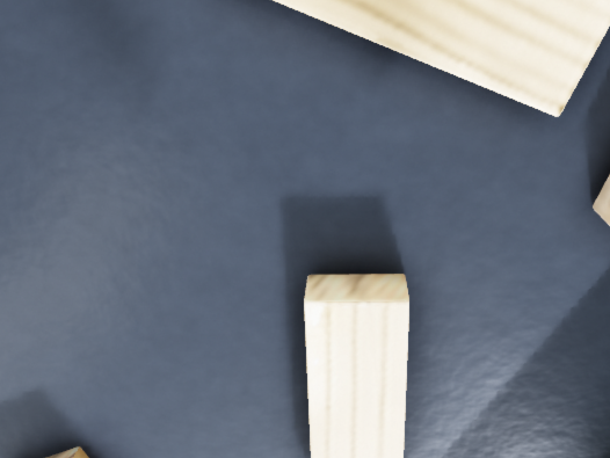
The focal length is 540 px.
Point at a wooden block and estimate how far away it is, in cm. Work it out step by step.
Position in the image: (369, 306)
Edges: (308, 396), (405, 396)
Size in pixels = 405 - 308 = 97 px
Actual size: about 2.1 cm
Depth = focal length * actual size / size in pixels = 540 * 2.1 / 97 = 11.7 cm
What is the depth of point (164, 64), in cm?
10.1
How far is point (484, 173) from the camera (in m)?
0.109
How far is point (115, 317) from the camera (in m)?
0.121
